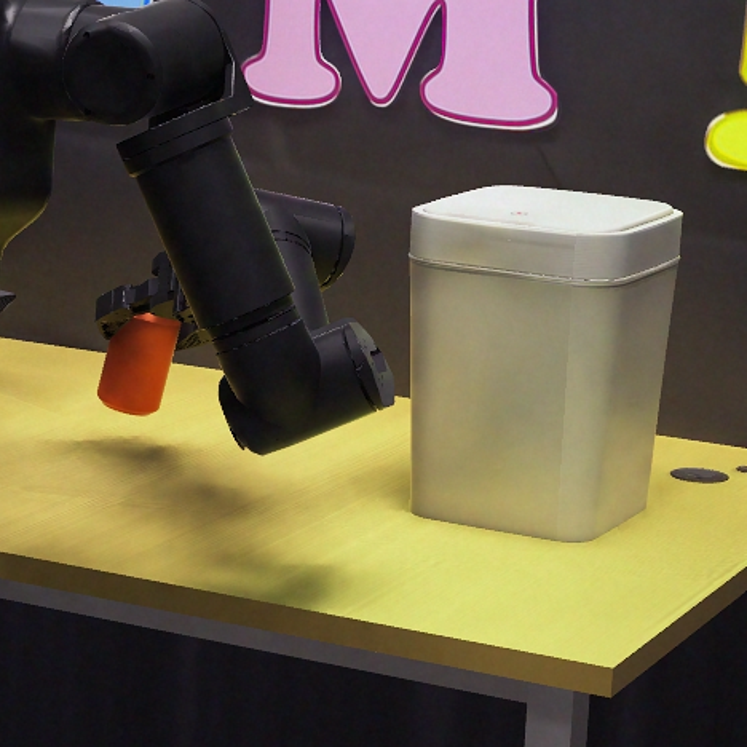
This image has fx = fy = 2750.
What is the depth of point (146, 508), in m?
2.614
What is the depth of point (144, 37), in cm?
215.2
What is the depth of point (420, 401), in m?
2.593
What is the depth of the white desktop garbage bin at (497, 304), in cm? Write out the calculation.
Actual size ≈ 33.8 cm
Opposite edges: (515, 534), (550, 188)
Size in pixels = sqrt((550 - 515)^2 + (534 - 188)^2) = 348 px
Depth = focal length * actual size / size in pixels = 2750 * 33.8 / 348 = 267.1 cm
